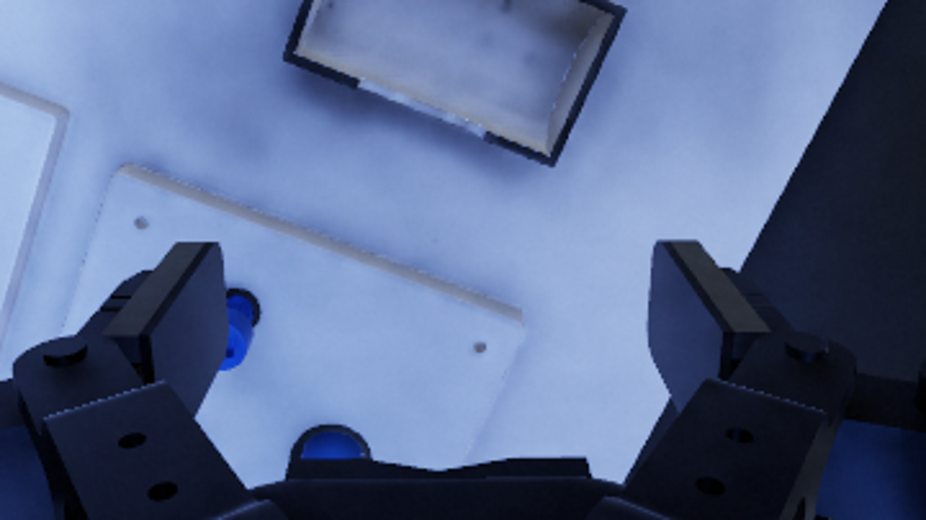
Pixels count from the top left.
lateral/vertical alignment correction for point (x=315, y=366)
Answer in cm. -> 3.2 cm to the left, 4.8 cm down
What's the along-axis gap between the gripper tips and point (x=315, y=366) (cm)? -> 5.5 cm
